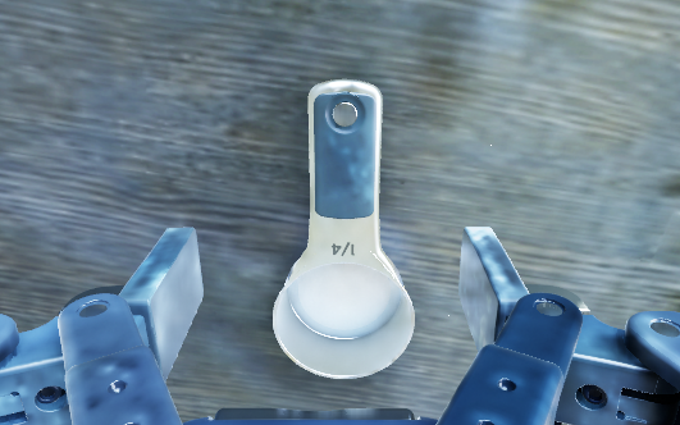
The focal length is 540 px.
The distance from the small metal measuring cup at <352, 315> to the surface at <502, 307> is 150 millimetres.
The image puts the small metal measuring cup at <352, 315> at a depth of 251 millimetres.
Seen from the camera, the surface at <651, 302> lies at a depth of 247 millimetres.
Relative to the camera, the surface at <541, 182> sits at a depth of 224 millimetres.
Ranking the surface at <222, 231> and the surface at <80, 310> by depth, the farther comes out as the surface at <222, 231>.
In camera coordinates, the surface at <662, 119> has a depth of 213 millimetres.
